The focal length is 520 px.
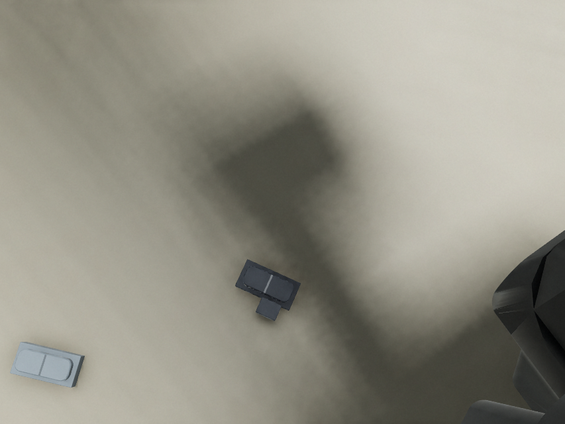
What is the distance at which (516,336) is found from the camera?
0.151 ft

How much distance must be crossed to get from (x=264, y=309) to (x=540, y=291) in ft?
0.310

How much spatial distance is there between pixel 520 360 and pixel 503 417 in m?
0.076

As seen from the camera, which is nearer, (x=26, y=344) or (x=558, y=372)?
(x=558, y=372)

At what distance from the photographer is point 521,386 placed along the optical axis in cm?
10.3

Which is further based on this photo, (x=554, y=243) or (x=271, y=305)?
(x=271, y=305)

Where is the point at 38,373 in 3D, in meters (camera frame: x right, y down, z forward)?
(-0.060, 0.040, 0.128)

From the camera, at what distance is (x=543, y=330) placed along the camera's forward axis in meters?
0.042

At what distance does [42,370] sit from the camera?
0.421 feet

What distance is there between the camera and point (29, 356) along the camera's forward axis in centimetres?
12.9

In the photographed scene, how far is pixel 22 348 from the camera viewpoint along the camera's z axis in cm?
13.1

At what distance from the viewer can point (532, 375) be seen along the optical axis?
88 millimetres

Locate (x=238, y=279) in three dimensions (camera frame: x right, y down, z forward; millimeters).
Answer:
(-12, 18, 138)

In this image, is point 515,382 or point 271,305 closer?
point 515,382

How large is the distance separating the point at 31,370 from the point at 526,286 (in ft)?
0.402

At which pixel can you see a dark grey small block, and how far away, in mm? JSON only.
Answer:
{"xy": [269, 307], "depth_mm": 132}

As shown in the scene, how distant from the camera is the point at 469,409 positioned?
0.026 m
